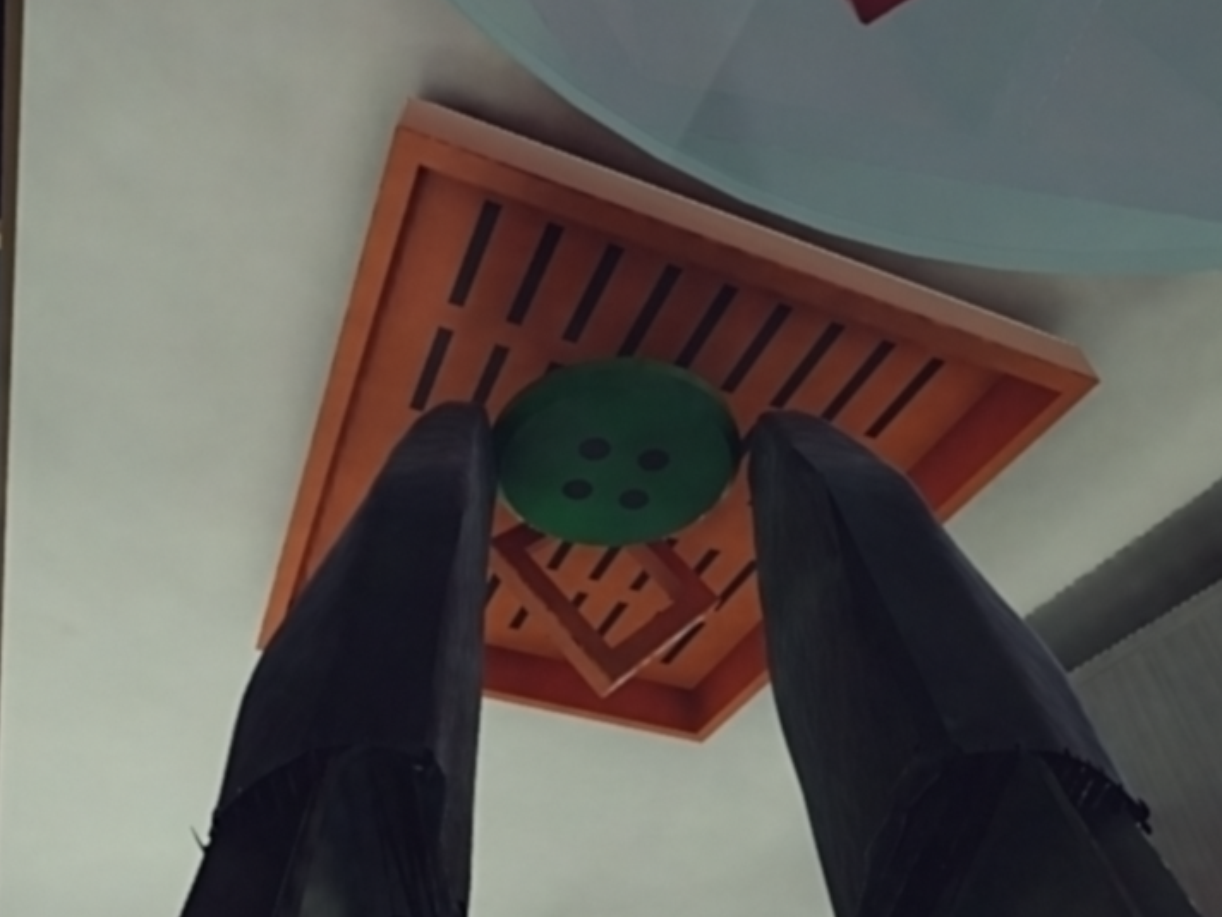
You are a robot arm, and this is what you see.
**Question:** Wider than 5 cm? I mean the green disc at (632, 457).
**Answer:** no

